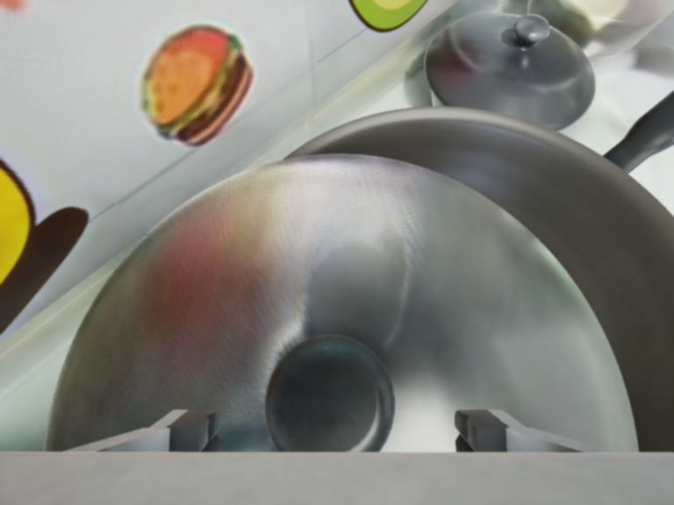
Camera distance of the surface at <254, 476>, in inches?
2.0 in, roughly.
How far into the scene is the surface at <108, 193>, counting from the camera, in inches?
Somewhere near 11.1 in.
Give me the depth of the surface at <527, 161>. Answer in inches.
Roughly 10.5 in from the viewpoint.
Is the surface at <597, 3> in excess of 10 in from the lens?
yes
Does the surface at <495, 176> appear closer to the camera than the surface at <454, 410> in this picture?
no
Depth to the surface at <622, 89>, please. Answer in inches.
It's about 19.1 in away.
Can you measure the surface at <527, 161> to the surface at <597, 3>, in inches?
My estimate is 13.6 in.
